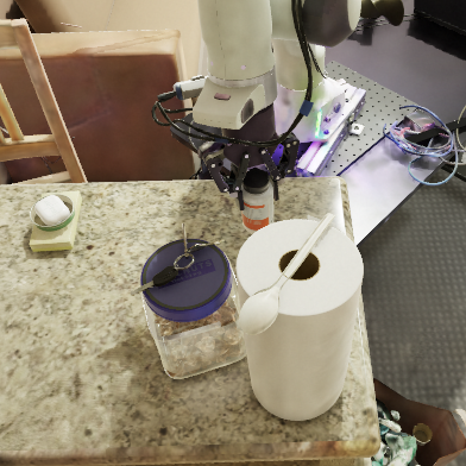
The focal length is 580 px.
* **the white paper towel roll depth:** 23 in.
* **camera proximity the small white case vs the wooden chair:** The small white case.
